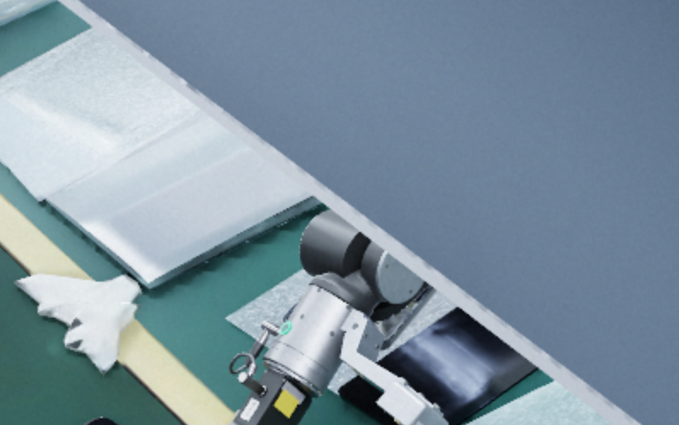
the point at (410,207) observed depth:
1.37 m
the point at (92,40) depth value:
2.74 m
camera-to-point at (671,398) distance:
1.19 m
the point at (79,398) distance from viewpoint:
2.22 m
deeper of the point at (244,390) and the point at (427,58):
The point at (244,390)
